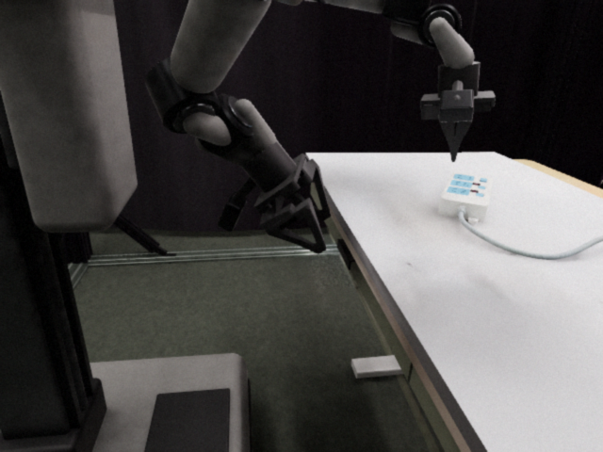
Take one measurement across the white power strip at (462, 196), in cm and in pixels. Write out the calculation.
Physical span: about 7.0 cm
Endpoints: (443, 192), (489, 202)
Span in pixels = sqrt((489 - 443)^2 + (202 - 192)^2) = 47 px
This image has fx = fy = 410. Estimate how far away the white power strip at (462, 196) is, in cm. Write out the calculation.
Depth = focal length * physical span / span in pixels = 410 * 7.0 / 47 = 61.1 cm
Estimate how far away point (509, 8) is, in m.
1.82
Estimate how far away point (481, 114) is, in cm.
199.7
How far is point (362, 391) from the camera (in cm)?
113.9
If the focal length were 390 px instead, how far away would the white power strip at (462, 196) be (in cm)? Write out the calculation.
Depth = focal length * physical span / span in pixels = 390 * 7.0 / 47 = 58.1 cm
